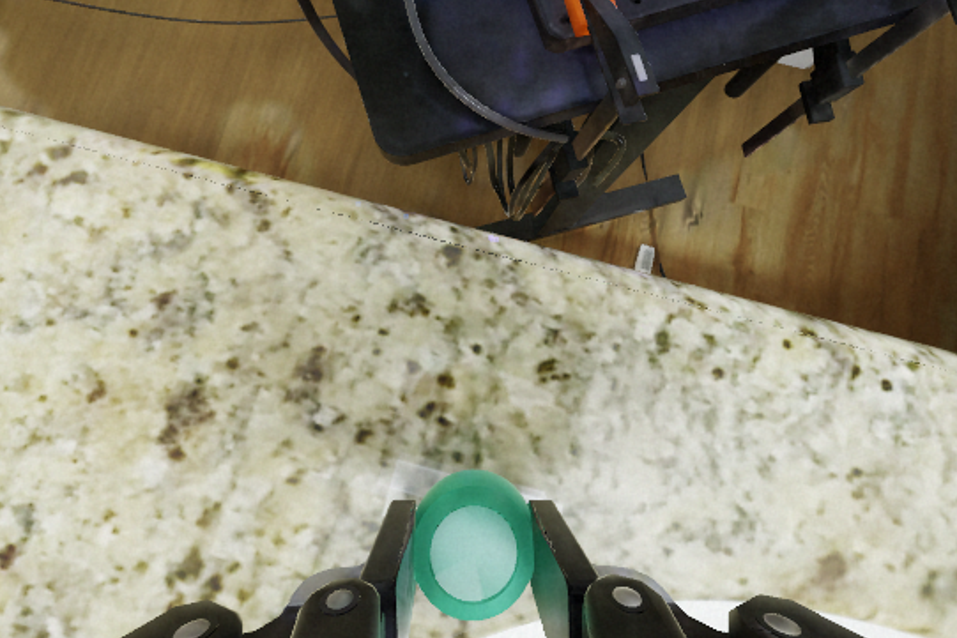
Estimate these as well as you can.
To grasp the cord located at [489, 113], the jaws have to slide right.
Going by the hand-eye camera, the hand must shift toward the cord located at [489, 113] up.
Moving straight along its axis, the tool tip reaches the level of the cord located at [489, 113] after 13 centimetres.
